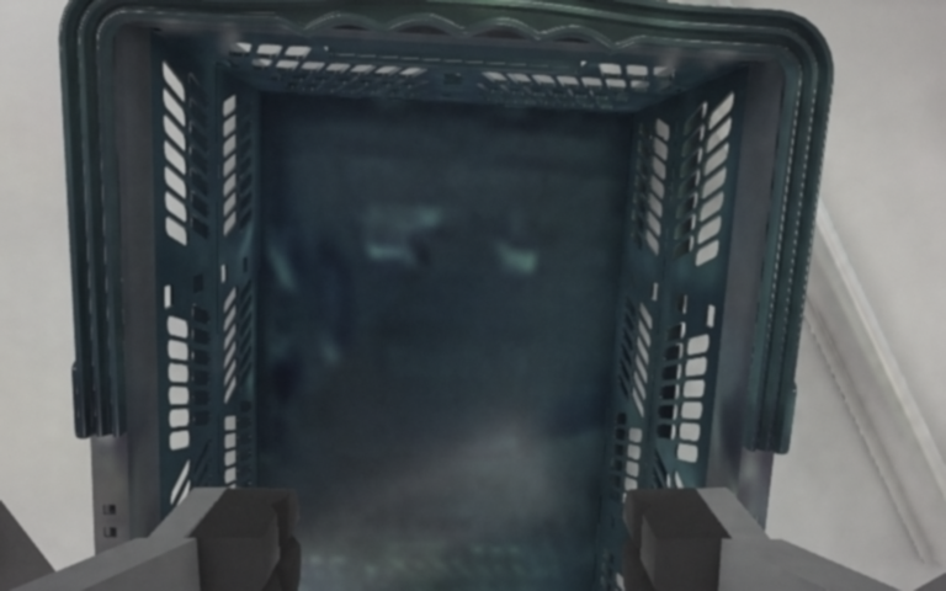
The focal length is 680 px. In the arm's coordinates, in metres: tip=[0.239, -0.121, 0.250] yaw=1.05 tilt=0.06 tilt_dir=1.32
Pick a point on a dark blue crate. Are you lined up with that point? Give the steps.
Dark blue crate: pixel (484, 432)
Spot straight below the gripper: (443, 293)
Offset right in the picture: about 0.022 m
Offset up in the picture: about -0.074 m
Picture right, in the arm's axes = (cos(yaw), sin(yaw)) = (cos(1.05), sin(1.05)) = (0.498, 0.867)
Picture up, in the arm's axes = (-sin(yaw), cos(yaw)) = (-0.867, 0.498)
Move = offset right * picture right + offset up * picture up = 0.022 * (0.498, 0.867) + (-0.074) * (-0.867, 0.498) = (0.075, -0.018) m
New position = tip + move = (0.239, -0.121) + (0.075, -0.018) = (0.314, -0.139) m
Length of the move = sqrt(0.075^2 + (-0.018)^2) = 0.077 m
Lined up (within 0.02 m)? 0.077 >= 0.02, so no
